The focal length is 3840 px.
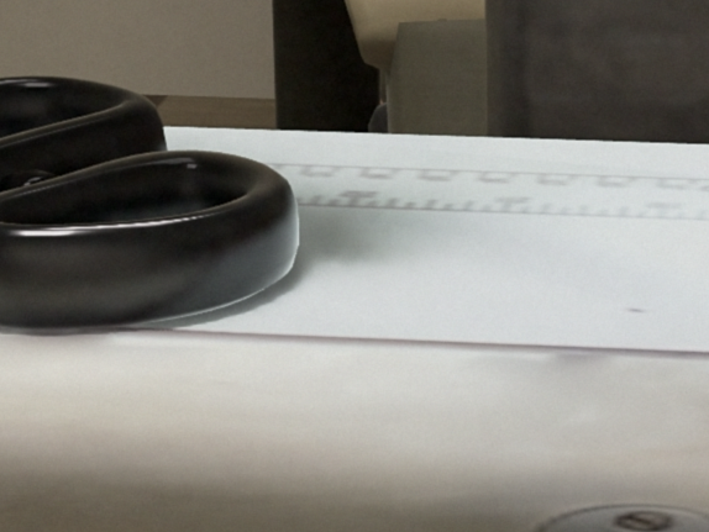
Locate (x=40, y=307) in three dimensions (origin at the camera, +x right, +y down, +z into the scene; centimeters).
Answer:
(-4.5, 0.6, 55.6)

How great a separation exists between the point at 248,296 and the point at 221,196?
0.03 m

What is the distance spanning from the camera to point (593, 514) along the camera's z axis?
486mm

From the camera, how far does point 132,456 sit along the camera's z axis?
509mm

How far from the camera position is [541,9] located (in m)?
0.78

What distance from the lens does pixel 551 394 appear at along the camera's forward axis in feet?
1.74

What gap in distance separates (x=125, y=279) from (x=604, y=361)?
71 mm

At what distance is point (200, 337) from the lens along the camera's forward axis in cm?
55.5

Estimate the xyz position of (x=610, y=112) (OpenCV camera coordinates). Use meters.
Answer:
(0.052, -0.031, 0.781)

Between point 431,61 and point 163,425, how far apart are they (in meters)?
0.70

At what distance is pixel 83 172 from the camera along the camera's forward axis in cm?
58.7

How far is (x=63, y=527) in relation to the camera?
48.5 centimetres

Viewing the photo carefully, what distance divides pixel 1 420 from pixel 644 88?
28.2cm

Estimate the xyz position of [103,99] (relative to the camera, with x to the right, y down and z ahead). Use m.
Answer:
(-0.041, -0.027, 0.628)

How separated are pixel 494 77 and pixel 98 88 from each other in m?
0.17

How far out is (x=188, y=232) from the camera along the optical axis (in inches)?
22.05

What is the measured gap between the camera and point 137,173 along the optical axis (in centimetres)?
59.2
